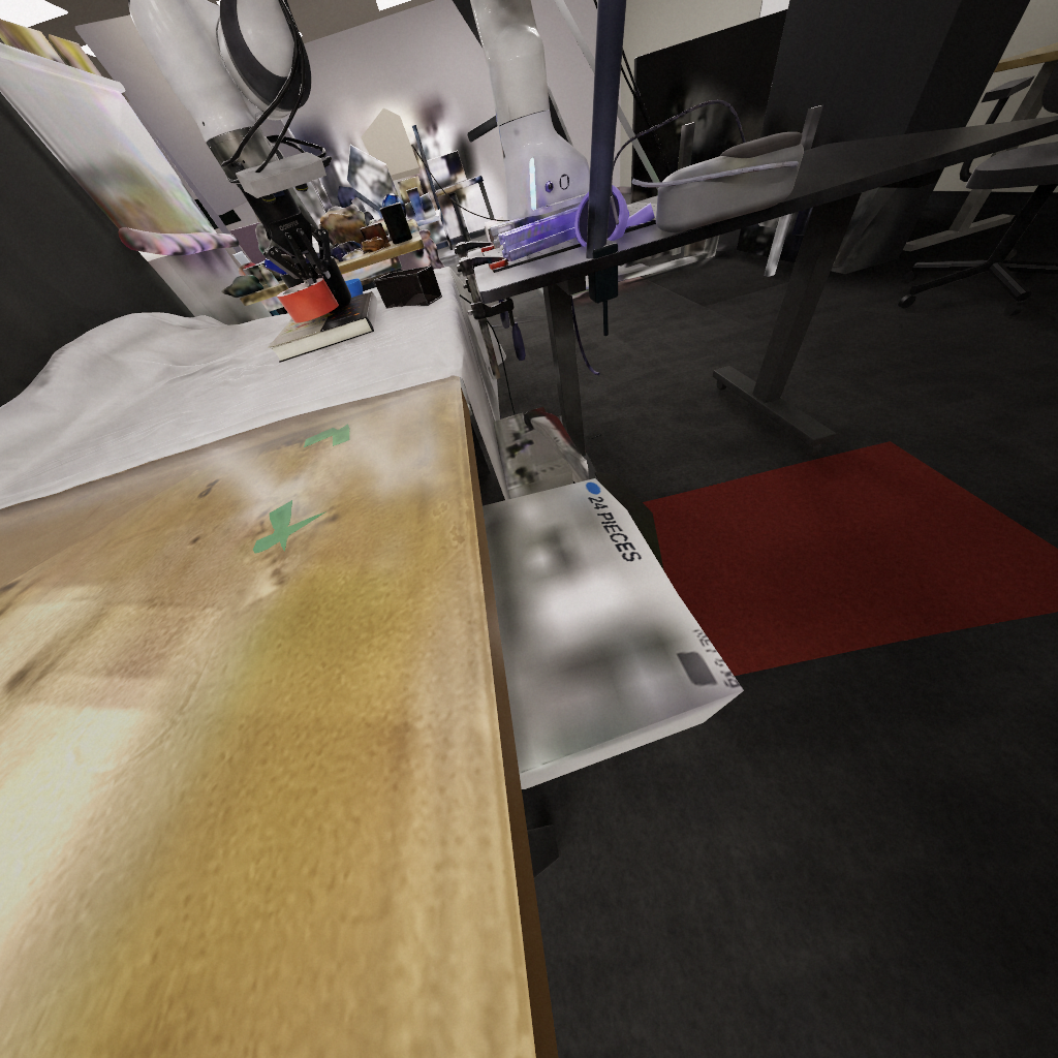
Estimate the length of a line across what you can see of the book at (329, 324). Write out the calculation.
Actual size ~ 24.6 cm
Edge pixels: (269, 345), (376, 309)
Size in the image = sqrt((376 - 269)**2 + (345 - 309)**2) = 113 px
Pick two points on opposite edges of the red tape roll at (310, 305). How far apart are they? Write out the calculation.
Actual size ~ 9.5 cm
Edge pixels: (287, 311), (329, 290)
Size in the image = sqrt((329 - 287)**2 + (311 - 290)**2) = 47 px
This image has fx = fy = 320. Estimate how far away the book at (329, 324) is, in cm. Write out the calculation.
Depth = focal length * actual size / size in the image = 320 * 24.6 / 113 = 69.7 cm
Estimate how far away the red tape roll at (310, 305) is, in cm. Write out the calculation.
Depth = focal length * actual size / size in the image = 320 * 9.5 / 47 = 64.7 cm
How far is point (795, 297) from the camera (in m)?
1.019
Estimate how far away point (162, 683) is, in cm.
21.6
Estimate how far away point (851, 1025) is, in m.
0.465
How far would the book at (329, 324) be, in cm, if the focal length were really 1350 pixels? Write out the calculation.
Depth = focal length * actual size / size in the image = 1350 * 24.6 / 113 = 293.9 cm
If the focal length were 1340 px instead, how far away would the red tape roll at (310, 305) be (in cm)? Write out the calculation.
Depth = focal length * actual size / size in the image = 1340 * 9.5 / 47 = 270.9 cm
